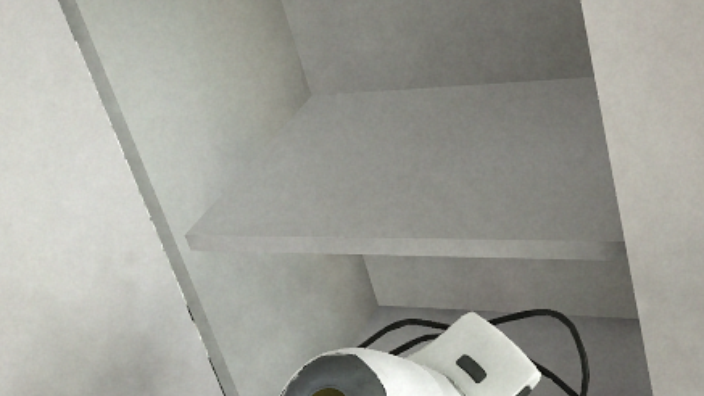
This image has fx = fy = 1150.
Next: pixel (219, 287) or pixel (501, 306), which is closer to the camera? pixel (219, 287)
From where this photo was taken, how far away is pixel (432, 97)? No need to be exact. 122 centimetres
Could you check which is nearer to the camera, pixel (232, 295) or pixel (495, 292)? pixel (232, 295)
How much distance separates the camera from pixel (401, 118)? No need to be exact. 120 centimetres
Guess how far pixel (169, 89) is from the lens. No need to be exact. 109 centimetres
